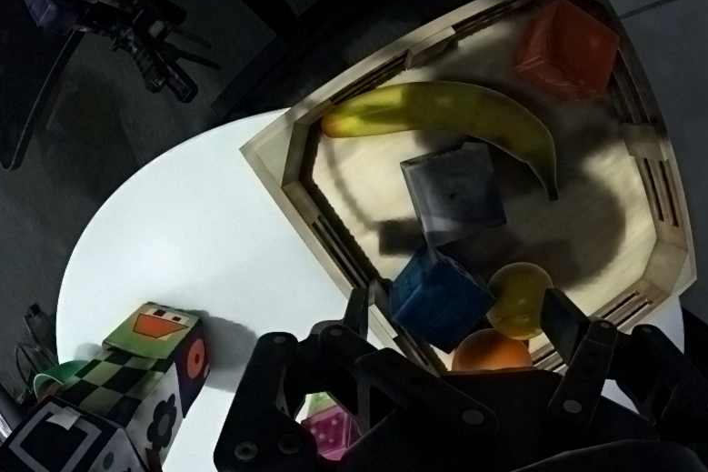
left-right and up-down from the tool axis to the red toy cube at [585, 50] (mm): right: 99 / up: 148
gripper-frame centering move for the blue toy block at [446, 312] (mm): right: 7 / down: 38
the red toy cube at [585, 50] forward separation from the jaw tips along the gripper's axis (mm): 57
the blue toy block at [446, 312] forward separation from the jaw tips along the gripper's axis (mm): 53
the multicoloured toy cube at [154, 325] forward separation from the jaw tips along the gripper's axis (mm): 63
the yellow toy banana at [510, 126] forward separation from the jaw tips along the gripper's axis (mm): 70
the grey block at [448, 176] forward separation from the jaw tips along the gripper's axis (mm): 54
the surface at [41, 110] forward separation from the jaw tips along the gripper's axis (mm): 53
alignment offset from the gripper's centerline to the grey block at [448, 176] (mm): right: 3 / up: 53
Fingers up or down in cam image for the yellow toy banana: up
